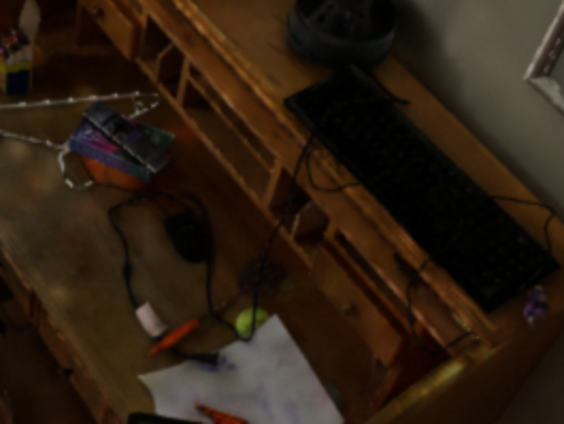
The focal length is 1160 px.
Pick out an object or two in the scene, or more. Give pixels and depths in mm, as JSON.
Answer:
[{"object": "white paper sheet", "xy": [282, 388], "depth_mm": 1942}, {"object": "black keyboard", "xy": [486, 254], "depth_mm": 1645}, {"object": "desk lamp", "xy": [352, 11], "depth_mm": 1822}]

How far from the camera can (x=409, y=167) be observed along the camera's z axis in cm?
171.9

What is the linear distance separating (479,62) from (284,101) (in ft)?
0.978

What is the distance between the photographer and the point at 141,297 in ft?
6.625

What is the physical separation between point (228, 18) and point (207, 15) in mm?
34

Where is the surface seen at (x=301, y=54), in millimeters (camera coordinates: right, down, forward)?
(26, -245, 1861)

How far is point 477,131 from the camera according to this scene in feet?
6.151

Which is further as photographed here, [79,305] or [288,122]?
[79,305]

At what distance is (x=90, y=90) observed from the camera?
2.325m

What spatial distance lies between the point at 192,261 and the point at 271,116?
37.9 cm

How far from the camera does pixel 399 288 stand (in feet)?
5.464

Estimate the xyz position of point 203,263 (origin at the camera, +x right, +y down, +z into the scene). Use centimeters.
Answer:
(-14.2, 9.2, 209.8)

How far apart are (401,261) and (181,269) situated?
0.541 meters

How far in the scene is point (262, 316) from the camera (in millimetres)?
1973

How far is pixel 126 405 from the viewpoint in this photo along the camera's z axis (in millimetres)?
1873

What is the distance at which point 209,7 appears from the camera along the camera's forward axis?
1.900m
